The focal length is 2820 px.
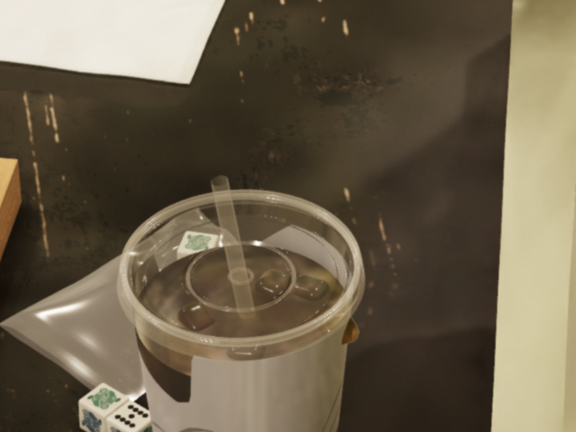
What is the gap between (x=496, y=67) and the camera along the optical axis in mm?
1410

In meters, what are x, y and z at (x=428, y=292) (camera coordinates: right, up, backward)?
(0.063, -0.034, -1.273)

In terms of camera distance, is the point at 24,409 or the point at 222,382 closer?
the point at 222,382

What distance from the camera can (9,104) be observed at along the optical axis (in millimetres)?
1391

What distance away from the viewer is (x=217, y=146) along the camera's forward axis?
1361 millimetres

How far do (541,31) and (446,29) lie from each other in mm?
160

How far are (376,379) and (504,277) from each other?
0.11 meters

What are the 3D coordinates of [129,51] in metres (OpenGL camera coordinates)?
(-0.079, 0.082, -1.421)

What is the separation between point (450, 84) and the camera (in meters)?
1.40

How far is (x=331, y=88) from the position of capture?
55.03 inches

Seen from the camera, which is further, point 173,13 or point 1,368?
point 173,13

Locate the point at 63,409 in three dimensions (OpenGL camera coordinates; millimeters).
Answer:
(-96, -83, -1214)

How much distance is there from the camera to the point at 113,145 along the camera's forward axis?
4.472 feet

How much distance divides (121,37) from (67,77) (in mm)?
41

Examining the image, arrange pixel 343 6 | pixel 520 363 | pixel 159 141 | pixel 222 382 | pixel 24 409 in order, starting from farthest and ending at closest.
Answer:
pixel 343 6, pixel 159 141, pixel 24 409, pixel 520 363, pixel 222 382

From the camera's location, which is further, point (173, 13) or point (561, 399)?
point (173, 13)

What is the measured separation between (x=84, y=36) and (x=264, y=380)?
44.3cm

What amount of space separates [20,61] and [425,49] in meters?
0.20

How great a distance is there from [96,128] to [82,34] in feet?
0.25

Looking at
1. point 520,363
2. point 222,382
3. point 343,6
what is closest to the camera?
point 222,382

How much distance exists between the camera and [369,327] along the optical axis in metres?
1.25

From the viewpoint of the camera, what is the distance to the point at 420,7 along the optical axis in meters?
1.45

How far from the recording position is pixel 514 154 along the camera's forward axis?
3.969ft
